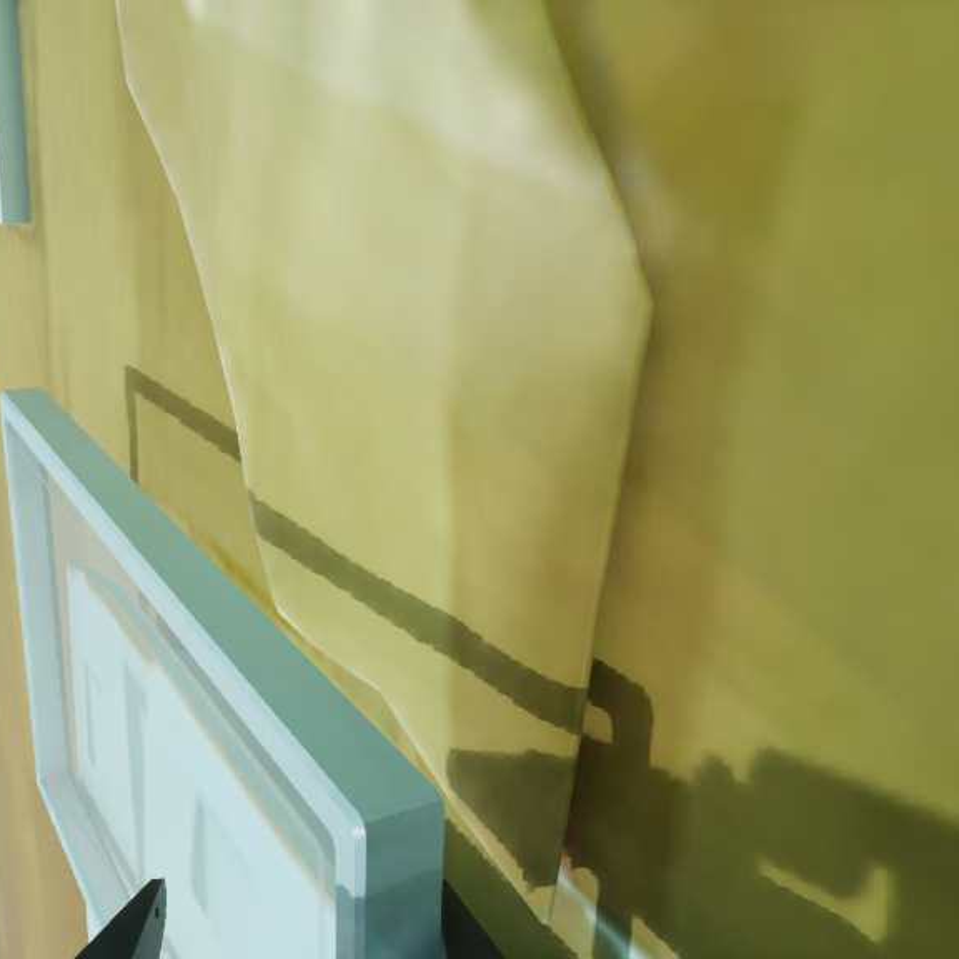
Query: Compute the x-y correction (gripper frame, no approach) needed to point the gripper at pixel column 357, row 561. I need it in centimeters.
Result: 0.8 cm right, 3.8 cm up.
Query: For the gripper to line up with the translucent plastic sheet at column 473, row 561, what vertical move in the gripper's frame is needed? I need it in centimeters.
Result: 4.7 cm up.
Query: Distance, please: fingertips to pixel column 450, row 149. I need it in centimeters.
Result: 11.0 cm.
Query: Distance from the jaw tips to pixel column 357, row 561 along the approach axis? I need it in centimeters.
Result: 4.3 cm.
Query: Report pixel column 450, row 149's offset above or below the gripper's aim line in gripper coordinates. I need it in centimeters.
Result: 10.7 cm up.
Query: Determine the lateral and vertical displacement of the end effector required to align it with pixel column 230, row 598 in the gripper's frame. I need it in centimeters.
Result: 1.4 cm left, 3.4 cm up.
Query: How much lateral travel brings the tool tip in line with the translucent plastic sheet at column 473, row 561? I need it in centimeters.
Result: 2.6 cm right.
